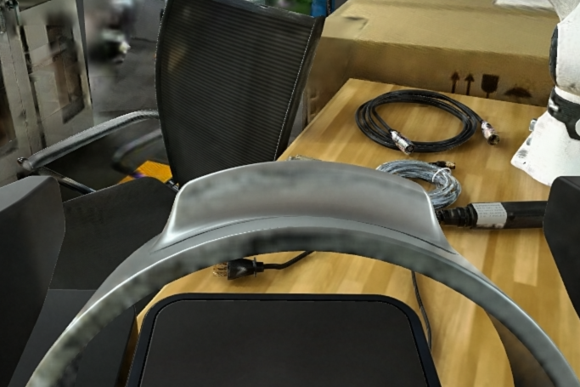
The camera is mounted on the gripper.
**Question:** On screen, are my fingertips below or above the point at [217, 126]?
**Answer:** below

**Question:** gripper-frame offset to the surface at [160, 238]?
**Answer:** 2.8 centimeters left; 1.7 centimeters down; 1.7 centimeters forward

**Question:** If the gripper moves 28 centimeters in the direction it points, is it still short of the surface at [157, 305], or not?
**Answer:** no

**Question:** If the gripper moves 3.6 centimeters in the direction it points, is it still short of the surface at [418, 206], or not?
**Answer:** no

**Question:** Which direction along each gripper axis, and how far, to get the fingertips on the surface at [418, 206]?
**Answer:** 2.4 centimeters right; 1.1 centimeters down; 1.9 centimeters forward

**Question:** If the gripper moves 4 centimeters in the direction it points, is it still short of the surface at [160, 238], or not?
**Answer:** no

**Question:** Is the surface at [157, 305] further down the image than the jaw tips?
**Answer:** yes

